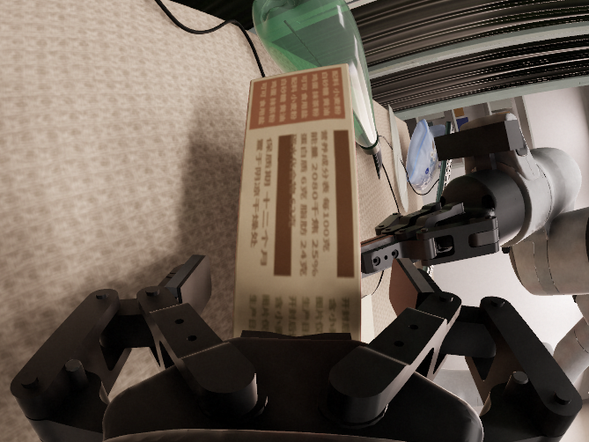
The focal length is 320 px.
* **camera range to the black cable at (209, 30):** 20 cm
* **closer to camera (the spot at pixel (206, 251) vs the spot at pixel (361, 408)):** the spot at pixel (361, 408)
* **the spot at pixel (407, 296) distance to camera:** 12 cm
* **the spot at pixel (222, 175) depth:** 21 cm
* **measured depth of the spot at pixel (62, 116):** 11 cm
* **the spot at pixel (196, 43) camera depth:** 20 cm
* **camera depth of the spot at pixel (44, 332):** 10 cm
